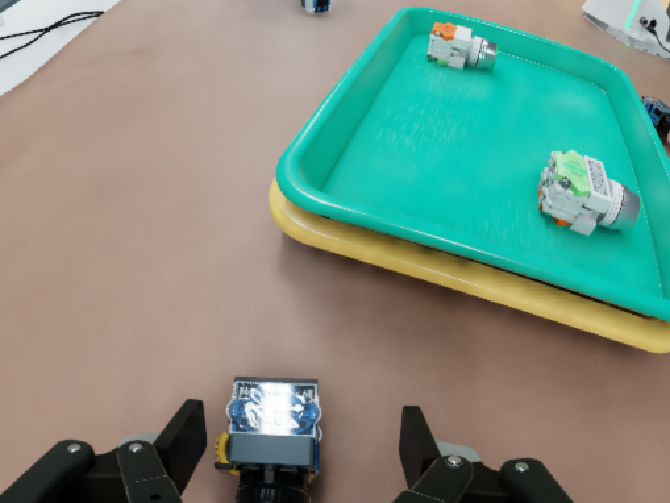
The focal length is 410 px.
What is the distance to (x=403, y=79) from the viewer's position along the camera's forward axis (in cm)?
31.8

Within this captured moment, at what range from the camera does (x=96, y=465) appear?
94 millimetres

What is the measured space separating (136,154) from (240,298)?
0.172m

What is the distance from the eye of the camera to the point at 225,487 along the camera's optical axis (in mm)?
156

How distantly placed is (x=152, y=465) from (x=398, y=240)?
150mm

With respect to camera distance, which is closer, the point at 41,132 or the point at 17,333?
the point at 17,333

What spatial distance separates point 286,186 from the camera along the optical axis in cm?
19.3

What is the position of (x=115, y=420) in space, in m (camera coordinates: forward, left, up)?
(0.172, 0.109, -0.082)

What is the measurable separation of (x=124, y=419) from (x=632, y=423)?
26.7 centimetres

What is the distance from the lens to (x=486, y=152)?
259mm

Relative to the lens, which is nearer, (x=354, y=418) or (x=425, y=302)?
(x=354, y=418)

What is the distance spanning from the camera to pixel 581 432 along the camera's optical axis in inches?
6.74

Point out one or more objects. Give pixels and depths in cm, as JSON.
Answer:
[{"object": "red button", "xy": [658, 112], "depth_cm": 35.3}]

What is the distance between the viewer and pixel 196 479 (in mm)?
158

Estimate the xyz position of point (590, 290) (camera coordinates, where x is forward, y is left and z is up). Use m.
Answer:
(0.160, -0.114, -0.016)

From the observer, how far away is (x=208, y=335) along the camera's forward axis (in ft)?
0.673

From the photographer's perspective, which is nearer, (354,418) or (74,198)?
(354,418)

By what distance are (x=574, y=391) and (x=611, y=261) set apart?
0.078 m
